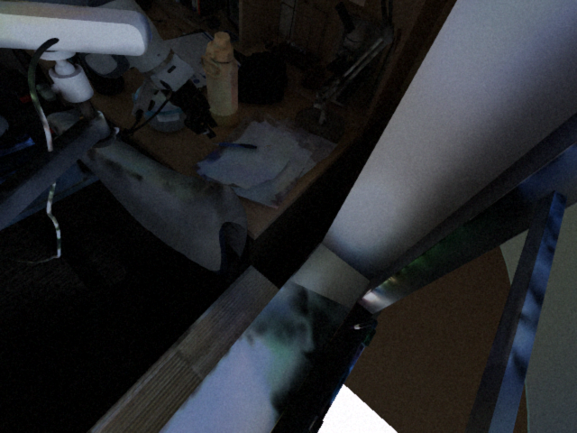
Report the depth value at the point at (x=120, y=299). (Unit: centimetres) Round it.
~122 cm
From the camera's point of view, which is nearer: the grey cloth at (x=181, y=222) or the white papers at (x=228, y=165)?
the grey cloth
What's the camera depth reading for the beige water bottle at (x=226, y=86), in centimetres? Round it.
~79 cm
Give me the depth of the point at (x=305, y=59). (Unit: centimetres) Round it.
~113 cm
